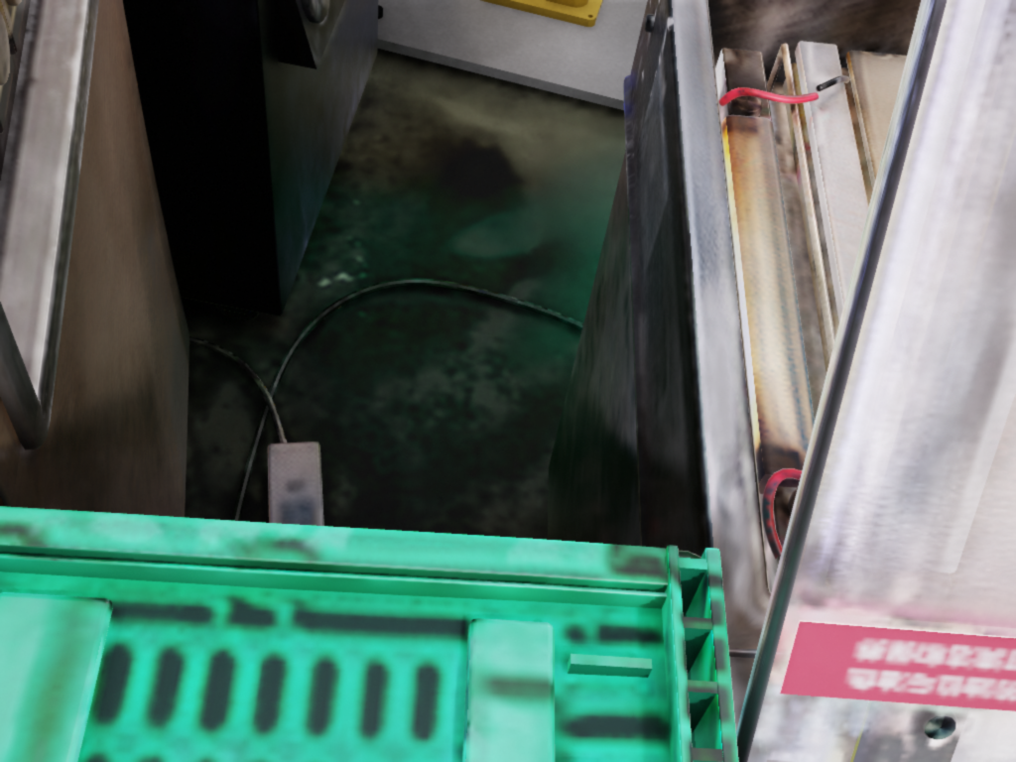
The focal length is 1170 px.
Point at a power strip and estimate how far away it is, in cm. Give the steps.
Pixel: (291, 503)
Edge pixels: (267, 485), (322, 483)
Apparent span = √((322 − 267)² + (485 − 483)²) = 55 px
Physical span ≈ 5.1 cm
Depth = focal length × physical span ÷ apparent span = 1170 × 5.1 ÷ 55 = 108.5 cm
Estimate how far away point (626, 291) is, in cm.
72.8
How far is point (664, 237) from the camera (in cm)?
57.6
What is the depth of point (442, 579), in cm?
35.2
